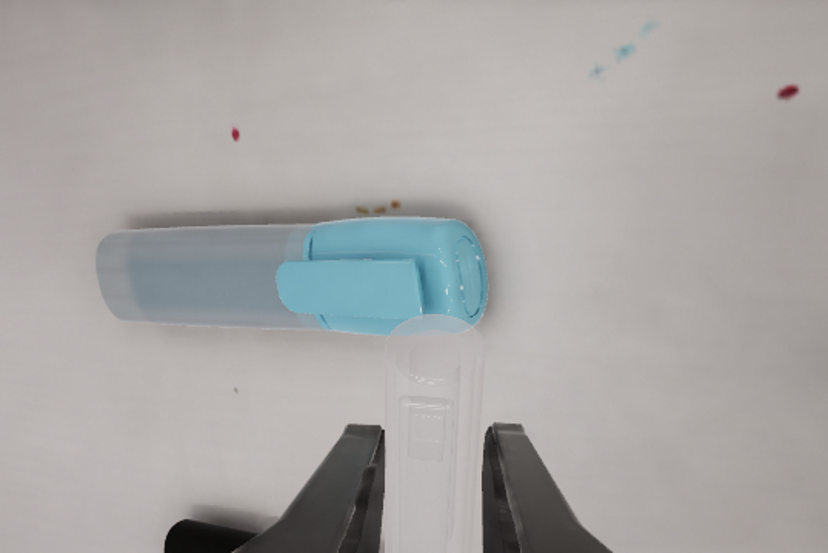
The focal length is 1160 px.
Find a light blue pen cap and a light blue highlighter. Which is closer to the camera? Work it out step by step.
Light blue pen cap: pixel (414, 264), depth ≈ 23.1 cm
Light blue highlighter: pixel (162, 287), depth ≈ 28.5 cm
Depths: 23.1 < 28.5
Closer: light blue pen cap
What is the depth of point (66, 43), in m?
0.306
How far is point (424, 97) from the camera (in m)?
0.242
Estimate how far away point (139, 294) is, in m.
0.292
